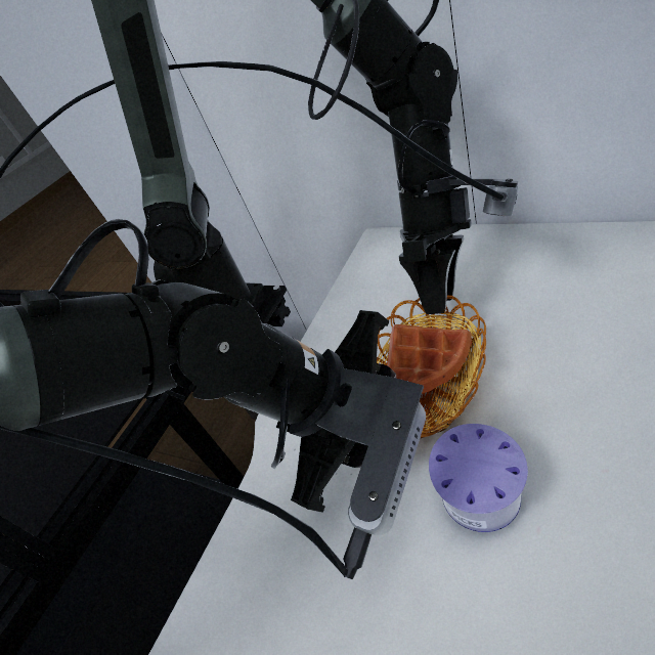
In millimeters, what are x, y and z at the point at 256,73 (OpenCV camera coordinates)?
(-100, -356, 648)

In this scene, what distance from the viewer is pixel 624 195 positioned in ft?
1.886

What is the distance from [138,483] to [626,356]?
762mm

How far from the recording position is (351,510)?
28.3 cm

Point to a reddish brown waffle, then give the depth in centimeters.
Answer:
[442, 351], 46.6 centimeters

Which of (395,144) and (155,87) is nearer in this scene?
(155,87)

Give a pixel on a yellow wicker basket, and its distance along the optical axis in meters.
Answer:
[452, 409], 0.462 meters

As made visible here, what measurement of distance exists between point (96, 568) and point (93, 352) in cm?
67.1

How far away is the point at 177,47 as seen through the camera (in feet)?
2.183

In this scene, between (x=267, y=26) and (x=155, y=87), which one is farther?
(x=267, y=26)

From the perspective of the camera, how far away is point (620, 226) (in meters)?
0.594

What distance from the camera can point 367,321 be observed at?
389 mm

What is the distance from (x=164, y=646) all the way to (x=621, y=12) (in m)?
0.721

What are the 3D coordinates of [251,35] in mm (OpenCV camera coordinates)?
(-101, -387, 611)

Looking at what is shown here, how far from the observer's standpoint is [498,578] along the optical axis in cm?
35.4

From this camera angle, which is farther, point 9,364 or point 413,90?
point 413,90

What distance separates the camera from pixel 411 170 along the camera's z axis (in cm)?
45.8

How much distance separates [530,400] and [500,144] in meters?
0.335

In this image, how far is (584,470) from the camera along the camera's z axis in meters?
0.393
